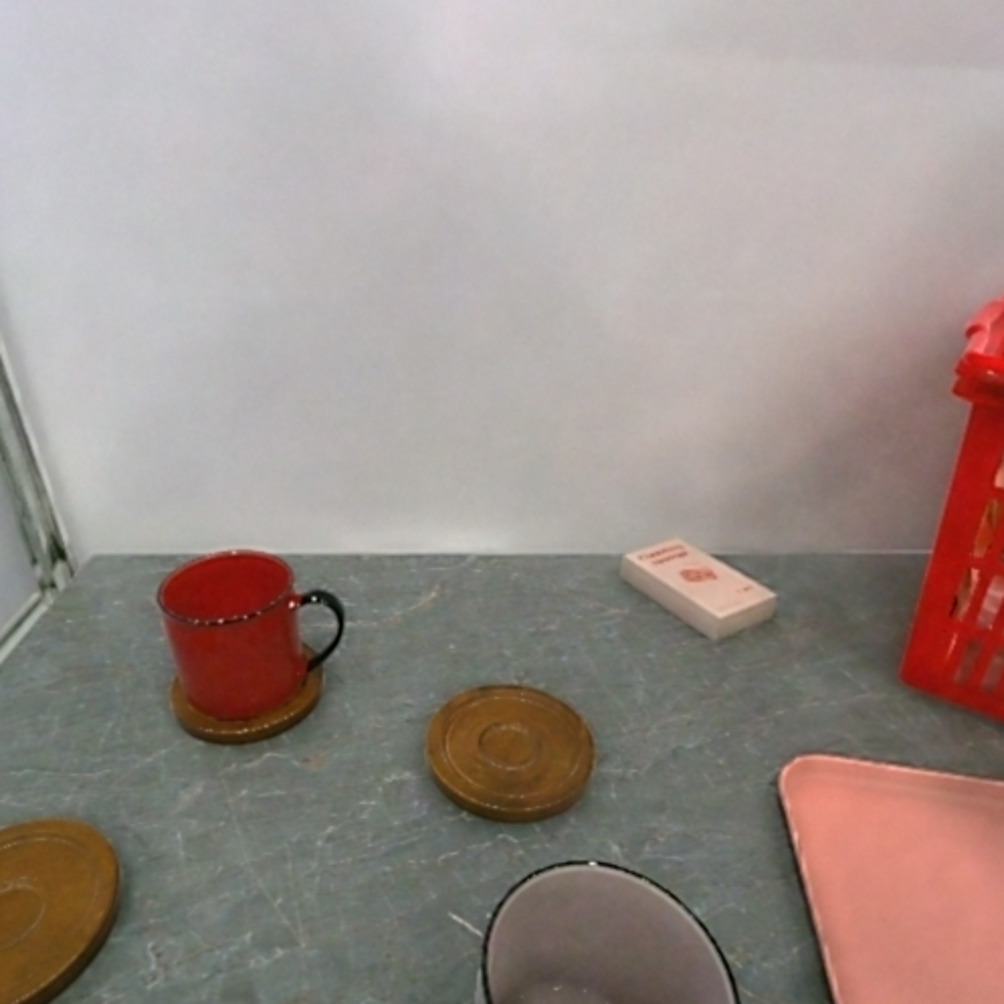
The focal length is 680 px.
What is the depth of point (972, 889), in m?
0.361
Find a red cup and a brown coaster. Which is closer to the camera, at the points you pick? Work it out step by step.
Red cup: at (225, 603), depth ≈ 50.7 cm
Brown coaster: at (495, 742), depth ≈ 45.2 cm
Compare the depths: 45.2 < 50.7
Closer to the camera: brown coaster
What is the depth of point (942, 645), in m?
0.540
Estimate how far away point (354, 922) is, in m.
0.353
